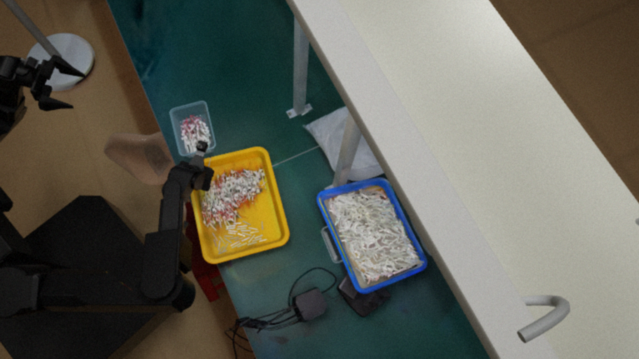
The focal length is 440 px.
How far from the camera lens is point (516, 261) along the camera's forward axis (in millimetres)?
773

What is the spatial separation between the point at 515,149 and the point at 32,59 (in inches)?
46.26

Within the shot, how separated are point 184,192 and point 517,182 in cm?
79.8

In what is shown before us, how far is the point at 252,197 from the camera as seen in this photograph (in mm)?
1366

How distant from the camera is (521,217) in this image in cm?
80.0

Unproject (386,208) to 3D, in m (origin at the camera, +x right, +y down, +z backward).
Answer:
(0.206, 0.090, -1.354)

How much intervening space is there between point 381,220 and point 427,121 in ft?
1.771

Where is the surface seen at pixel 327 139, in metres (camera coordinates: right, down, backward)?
(0.026, -0.123, -1.350)

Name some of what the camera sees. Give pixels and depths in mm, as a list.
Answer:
- metal post (298, 85): 1311 mm
- black cables (242, 322): 1208 mm
- blue tray (326, 194): 1342 mm
- yellow tray (267, 201): 1380 mm

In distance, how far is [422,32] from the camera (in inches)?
36.28

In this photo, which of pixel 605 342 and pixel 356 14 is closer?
pixel 605 342

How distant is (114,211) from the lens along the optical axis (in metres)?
1.852

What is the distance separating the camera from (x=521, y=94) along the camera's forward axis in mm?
886

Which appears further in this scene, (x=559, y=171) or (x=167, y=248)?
(x=167, y=248)

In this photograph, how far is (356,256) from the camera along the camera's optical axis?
1257 millimetres

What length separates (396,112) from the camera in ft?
1.807

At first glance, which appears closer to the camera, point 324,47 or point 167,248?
point 324,47

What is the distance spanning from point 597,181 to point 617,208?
5.9 centimetres
